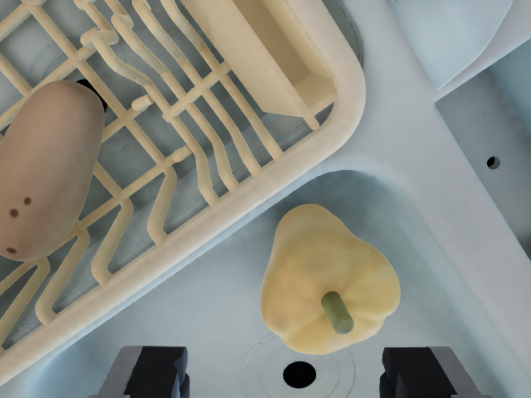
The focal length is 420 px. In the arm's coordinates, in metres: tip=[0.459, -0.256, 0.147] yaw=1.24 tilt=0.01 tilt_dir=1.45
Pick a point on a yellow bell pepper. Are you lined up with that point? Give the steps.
Yellow bell pepper: pixel (327, 288)
Going straight down, the gripper lands at: (276, 267)
Error right in the picture ≈ 0.018 m
Error up in the picture ≈ -0.006 m
Picture right, in the arm's axes = (cos(yaw), sin(yaw)) = (cos(1.24), sin(1.24)) = (0.325, 0.946)
Picture up, in the arm's axes = (-sin(yaw), cos(yaw)) = (-0.946, 0.325)
Move = error right * picture right + error up * picture up = 0.018 * (0.325, 0.946) + (-0.006) * (-0.946, 0.325) = (0.012, 0.015) m
Target = tip + move = (0.459, -0.256) + (0.012, 0.015) = (0.471, -0.241) m
Length of the move = sqrt(0.012^2 + 0.015^2) = 0.019 m
Lined up (within 0.02 m)? 0.019 < 0.02, so yes
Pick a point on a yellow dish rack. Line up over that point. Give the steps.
Yellow dish rack: pixel (299, 82)
Going straight down, the gripper lands at: (276, 267)
Error right in the picture ≈ 0.009 m
Error up in the picture ≈ 0.063 m
Picture right, in the arm's axes = (cos(yaw), sin(yaw)) = (cos(1.24), sin(1.24)) = (0.325, 0.946)
Picture up, in the arm's axes = (-sin(yaw), cos(yaw)) = (-0.946, 0.325)
Move = error right * picture right + error up * picture up = 0.009 * (0.325, 0.946) + 0.063 * (-0.946, 0.325) = (-0.057, 0.029) m
Target = tip + move = (0.459, -0.256) + (-0.057, 0.029) = (0.402, -0.227) m
Length of the move = sqrt((-0.057)^2 + 0.029^2) = 0.064 m
Already lined up (within 0.02 m)? 0.064 >= 0.02, so no
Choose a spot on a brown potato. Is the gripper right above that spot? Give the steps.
Brown potato: pixel (43, 152)
Going straight down, the gripper lands at: (276, 267)
Error right in the picture ≈ -0.084 m
Error up in the picture ≈ 0.040 m
Picture right, in the arm's axes = (cos(yaw), sin(yaw)) = (cos(1.24), sin(1.24)) = (0.325, 0.946)
Picture up, in the arm's axes = (-sin(yaw), cos(yaw)) = (-0.946, 0.325)
Move = error right * picture right + error up * picture up = -0.084 * (0.325, 0.946) + 0.040 * (-0.946, 0.325) = (-0.065, -0.066) m
Target = tip + move = (0.459, -0.256) + (-0.065, -0.066) = (0.394, -0.322) m
Length of the move = sqrt((-0.065)^2 + (-0.066)^2) = 0.093 m
Lined up (within 0.02 m)? 0.093 >= 0.02, so no
